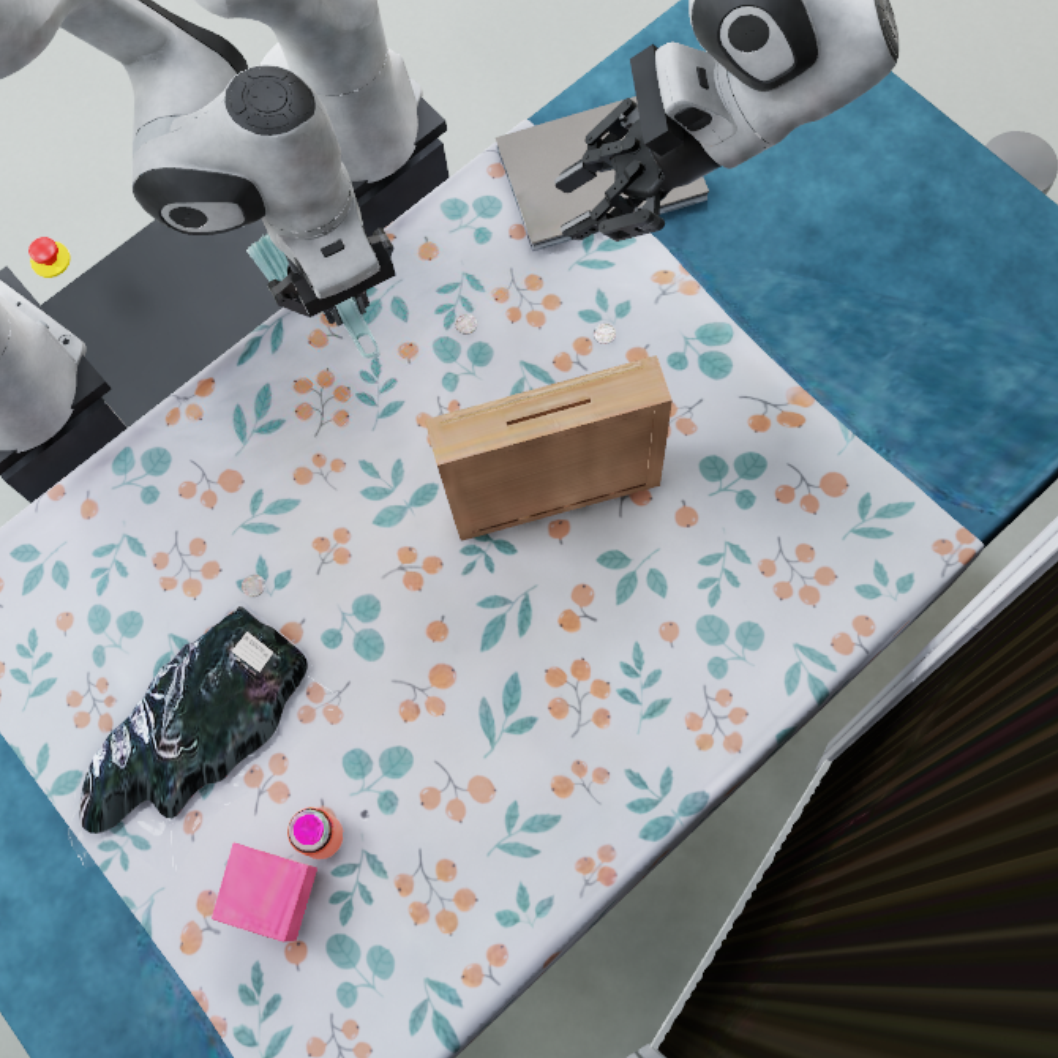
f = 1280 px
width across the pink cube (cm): 8.4
